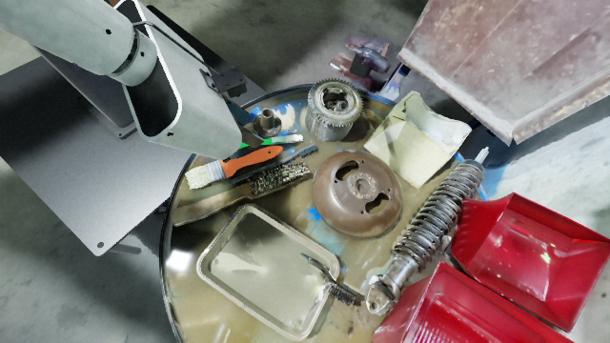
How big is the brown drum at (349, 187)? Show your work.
True span ~ 15.7 cm
Opposite edges: (323, 161), (390, 228)
Apparent span = sqrt((390 - 323)**2 + (228 - 161)**2) = 95 px
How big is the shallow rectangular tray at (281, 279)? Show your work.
True span ~ 17.5 cm
Opposite edges: (217, 234), (323, 305)
Apparent span = sqrt((323 - 217)**2 + (305 - 234)**2) = 128 px
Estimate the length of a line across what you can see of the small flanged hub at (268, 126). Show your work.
True span ~ 5.4 cm
Opposite edges: (257, 115), (276, 134)
Apparent span = sqrt((276 - 257)**2 + (134 - 115)**2) = 27 px
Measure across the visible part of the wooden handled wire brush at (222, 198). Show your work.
True span ~ 22.5 cm
Opposite edges: (170, 218), (306, 167)
Apparent span = sqrt((306 - 170)**2 + (218 - 167)**2) = 145 px
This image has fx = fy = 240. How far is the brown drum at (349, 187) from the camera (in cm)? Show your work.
Distance = focal length * true span / apparent span = 240 * 15.7 / 95 = 39.7 cm
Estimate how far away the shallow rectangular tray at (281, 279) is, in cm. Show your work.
Distance = focal length * true span / apparent span = 240 * 17.5 / 128 = 32.8 cm
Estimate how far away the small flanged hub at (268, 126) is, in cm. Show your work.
Distance = focal length * true span / apparent span = 240 * 5.4 / 27 = 48.0 cm
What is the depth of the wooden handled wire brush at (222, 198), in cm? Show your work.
Distance = focal length * true span / apparent span = 240 * 22.5 / 145 = 37.2 cm
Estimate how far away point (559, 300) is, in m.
0.308
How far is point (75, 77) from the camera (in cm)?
44.9
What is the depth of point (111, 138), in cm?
59.9
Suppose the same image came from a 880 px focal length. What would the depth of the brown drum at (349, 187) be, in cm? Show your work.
Distance = focal length * true span / apparent span = 880 * 15.7 / 95 = 145.4 cm
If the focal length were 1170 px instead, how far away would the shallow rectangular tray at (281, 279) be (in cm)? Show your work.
Distance = focal length * true span / apparent span = 1170 * 17.5 / 128 = 160.0 cm
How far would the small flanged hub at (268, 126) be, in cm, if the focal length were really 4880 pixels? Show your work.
Distance = focal length * true span / apparent span = 4880 * 5.4 / 27 = 976.0 cm
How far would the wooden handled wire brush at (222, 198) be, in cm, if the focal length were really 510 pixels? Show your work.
Distance = focal length * true span / apparent span = 510 * 22.5 / 145 = 79.1 cm
